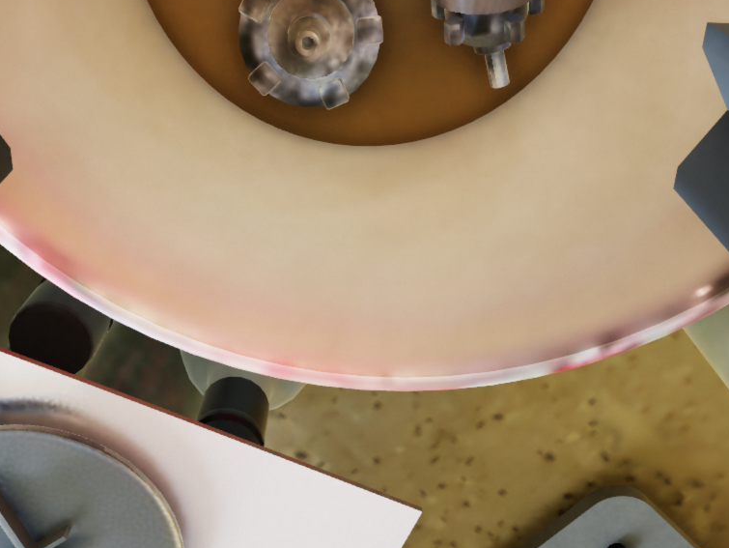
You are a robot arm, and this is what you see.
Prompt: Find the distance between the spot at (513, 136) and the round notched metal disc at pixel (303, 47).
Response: About 61 millimetres.

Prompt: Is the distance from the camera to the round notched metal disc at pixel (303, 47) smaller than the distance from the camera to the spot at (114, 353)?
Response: Yes

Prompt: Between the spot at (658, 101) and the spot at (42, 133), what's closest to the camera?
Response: The spot at (42, 133), by the look of it.

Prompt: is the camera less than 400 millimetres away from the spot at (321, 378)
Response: Yes

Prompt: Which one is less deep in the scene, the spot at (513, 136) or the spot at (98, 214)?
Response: Should be the spot at (98, 214).

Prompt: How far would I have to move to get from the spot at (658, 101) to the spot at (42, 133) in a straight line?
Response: I'd say 130 millimetres.

